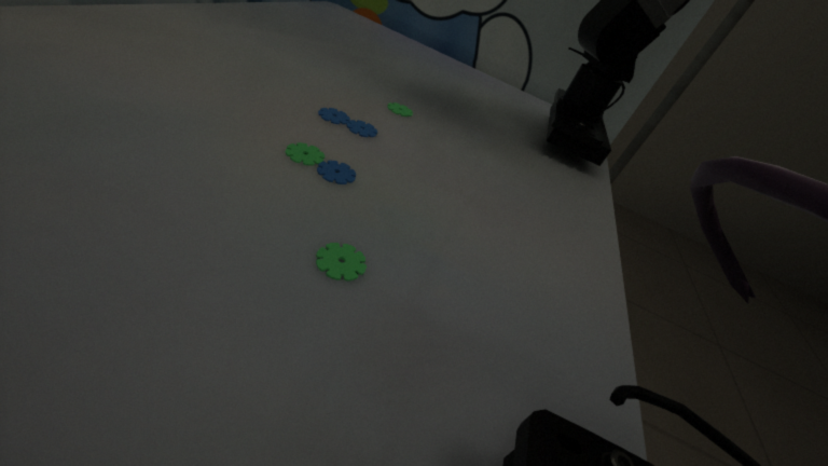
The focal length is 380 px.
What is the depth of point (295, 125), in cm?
36.2
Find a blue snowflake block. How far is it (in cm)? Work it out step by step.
Pixel: (328, 176)
Edge pixels: (318, 172), (355, 172)
Apparent size = 355 - 318 = 37 px
Actual size ≈ 3.2 cm
Depth = focal length · actual size / apparent size = 380 · 3.2 / 37 = 32.9 cm
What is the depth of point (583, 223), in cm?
40.5
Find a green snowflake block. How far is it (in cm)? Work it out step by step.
Pixel: (349, 274)
Edge pixels: (317, 259), (366, 264)
Apparent size = √((366 - 317)² + (264 - 259)²) = 49 px
Actual size ≈ 3.2 cm
Depth = focal length · actual size / apparent size = 380 · 3.2 / 49 = 24.8 cm
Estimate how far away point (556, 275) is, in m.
0.317
